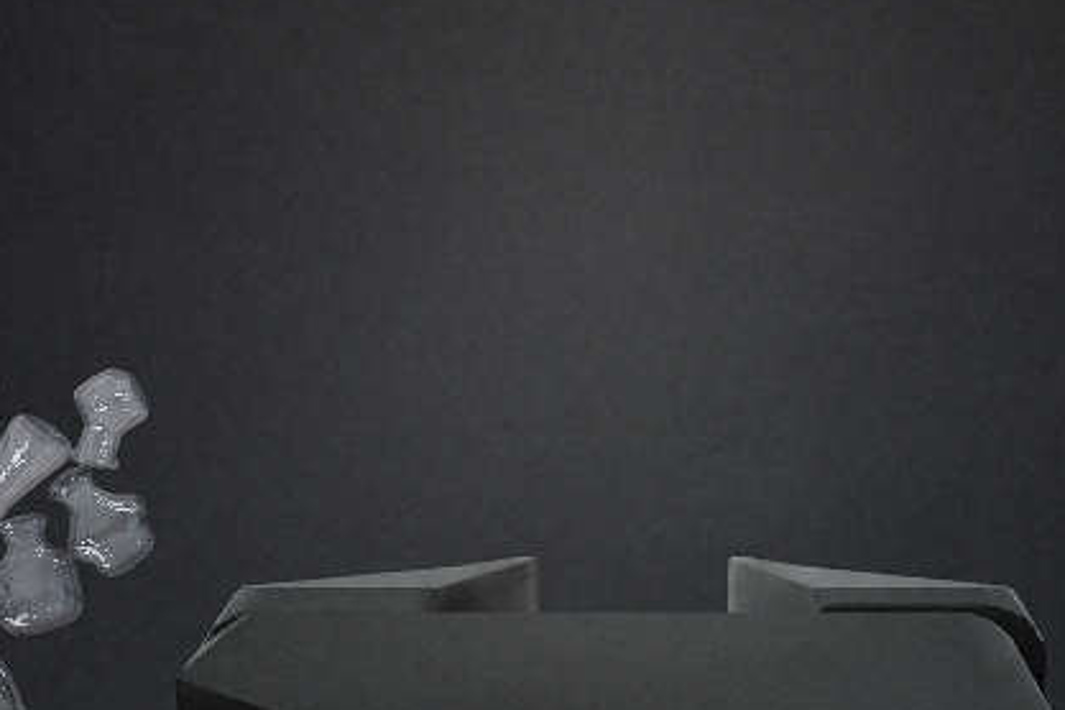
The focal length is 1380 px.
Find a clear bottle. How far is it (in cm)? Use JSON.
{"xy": [37, 601], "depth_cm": 29.0}
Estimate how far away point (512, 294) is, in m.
0.314
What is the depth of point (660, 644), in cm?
11.6
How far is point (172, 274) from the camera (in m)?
0.318
